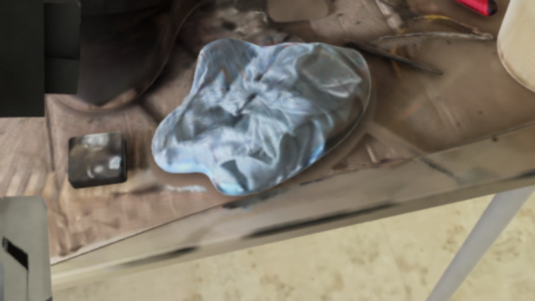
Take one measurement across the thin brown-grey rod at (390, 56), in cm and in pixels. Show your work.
Real size ≈ 10.1 cm
Edges: (344, 40), (442, 74)
Size in pixels = √((442 - 344)² + (74 - 40)²) = 104 px
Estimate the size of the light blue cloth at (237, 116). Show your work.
Real size ≈ 16.4 cm
Edges: (170, 113), (357, 123)
Size in pixels = √((357 - 170)² + (123 - 113)²) = 187 px
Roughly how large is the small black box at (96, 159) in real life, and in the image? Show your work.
Real size ≈ 4.9 cm
Edges: (67, 163), (126, 156)
Size in pixels = √((126 - 67)² + (163 - 156)²) = 59 px
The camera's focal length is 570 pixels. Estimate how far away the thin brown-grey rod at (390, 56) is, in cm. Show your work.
Distance = focal length × real size / size in pixels = 570 × 10.1 / 104 = 55.4 cm
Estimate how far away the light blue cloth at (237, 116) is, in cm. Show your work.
Distance = focal length × real size / size in pixels = 570 × 16.4 / 187 = 50.0 cm
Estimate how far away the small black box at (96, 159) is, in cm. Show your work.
Distance = focal length × real size / size in pixels = 570 × 4.9 / 59 = 47.3 cm
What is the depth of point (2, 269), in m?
0.13
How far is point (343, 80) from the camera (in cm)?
50.3
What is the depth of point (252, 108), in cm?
49.2
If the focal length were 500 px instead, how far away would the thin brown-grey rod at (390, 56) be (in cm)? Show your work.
Distance = focal length × real size / size in pixels = 500 × 10.1 / 104 = 48.6 cm
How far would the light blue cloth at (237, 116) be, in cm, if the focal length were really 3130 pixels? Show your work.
Distance = focal length × real size / size in pixels = 3130 × 16.4 / 187 = 274.5 cm
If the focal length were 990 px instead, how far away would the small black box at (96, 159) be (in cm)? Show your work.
Distance = focal length × real size / size in pixels = 990 × 4.9 / 59 = 82.2 cm
